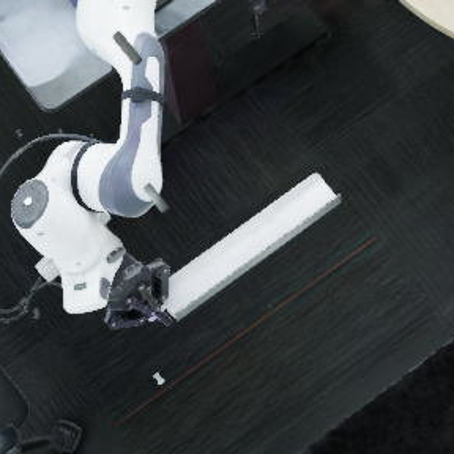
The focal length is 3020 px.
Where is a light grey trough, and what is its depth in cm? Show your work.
Pixel: (308, 204)
Endpoints: (165, 305), (329, 186)
Span in pixels = √((329 − 165)² + (305 − 186)²) = 203 px
Actual span ≈ 30.5 cm
Distance = focal length × actual span / span in pixels = 3020 × 30.5 / 203 = 453.7 cm
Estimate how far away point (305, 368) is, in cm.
555.8
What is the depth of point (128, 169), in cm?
422.9
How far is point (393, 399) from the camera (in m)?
5.538
